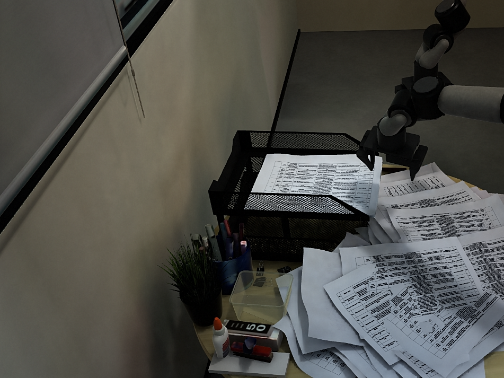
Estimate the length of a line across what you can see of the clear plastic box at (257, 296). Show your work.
Physical size ≈ 11.9 cm
Edges: (231, 294), (289, 299)
Size in the image = √((289 − 231)² + (299 − 294)²) = 58 px
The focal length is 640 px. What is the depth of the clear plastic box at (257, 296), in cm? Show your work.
Depth = focal length × physical size ÷ size in the image = 640 × 11.9 ÷ 58 = 131.3 cm
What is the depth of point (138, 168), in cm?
125.9
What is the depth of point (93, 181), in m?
1.063
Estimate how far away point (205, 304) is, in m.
1.243
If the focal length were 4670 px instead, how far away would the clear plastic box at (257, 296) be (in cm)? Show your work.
Depth = focal length × physical size ÷ size in the image = 4670 × 11.9 ÷ 58 = 958.2 cm
